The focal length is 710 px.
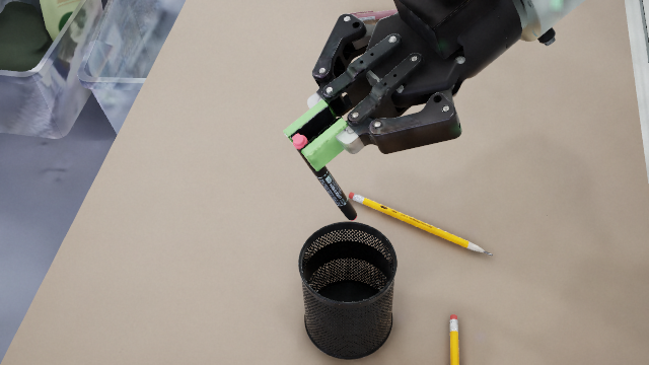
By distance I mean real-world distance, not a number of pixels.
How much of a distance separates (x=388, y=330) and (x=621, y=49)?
50.7 centimetres

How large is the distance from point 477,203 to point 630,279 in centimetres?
16.6

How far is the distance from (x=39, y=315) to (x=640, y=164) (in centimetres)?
64.7

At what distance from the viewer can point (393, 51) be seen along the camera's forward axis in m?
0.501

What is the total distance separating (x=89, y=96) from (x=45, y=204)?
42.1 cm

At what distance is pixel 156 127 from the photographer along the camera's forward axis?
84.1cm

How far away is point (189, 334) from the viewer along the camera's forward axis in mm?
666

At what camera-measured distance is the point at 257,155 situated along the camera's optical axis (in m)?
0.807

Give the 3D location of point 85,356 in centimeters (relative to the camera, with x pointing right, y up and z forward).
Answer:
(-22.1, -16.1, 65.5)

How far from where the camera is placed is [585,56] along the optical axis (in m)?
0.896

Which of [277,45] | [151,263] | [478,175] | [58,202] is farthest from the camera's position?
[58,202]

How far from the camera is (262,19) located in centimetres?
96.6

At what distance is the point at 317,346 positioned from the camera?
0.649 metres

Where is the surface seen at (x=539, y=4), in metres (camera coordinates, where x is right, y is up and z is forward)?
(0.145, 0.120, 0.476)

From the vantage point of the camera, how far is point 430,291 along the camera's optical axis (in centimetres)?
68.6

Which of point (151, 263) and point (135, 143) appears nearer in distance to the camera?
point (151, 263)

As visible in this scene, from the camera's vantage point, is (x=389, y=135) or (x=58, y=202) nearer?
(x=389, y=135)
